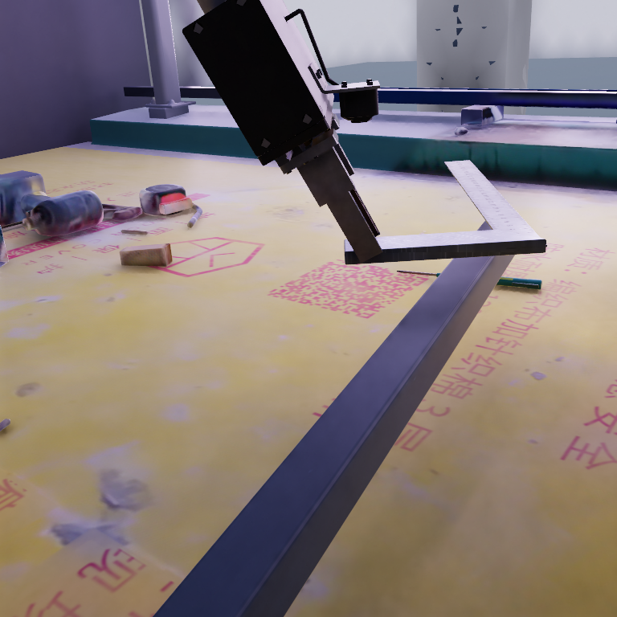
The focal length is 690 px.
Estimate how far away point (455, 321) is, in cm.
45.9
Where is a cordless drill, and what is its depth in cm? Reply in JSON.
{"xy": [73, 206], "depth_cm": 105.9}
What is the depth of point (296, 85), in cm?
37.2
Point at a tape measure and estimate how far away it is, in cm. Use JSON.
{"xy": [162, 198], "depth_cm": 113.8}
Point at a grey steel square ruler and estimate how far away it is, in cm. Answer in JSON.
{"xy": [519, 241], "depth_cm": 46.0}
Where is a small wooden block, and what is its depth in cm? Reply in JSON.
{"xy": [140, 253], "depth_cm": 90.9}
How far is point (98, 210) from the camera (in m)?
1.088
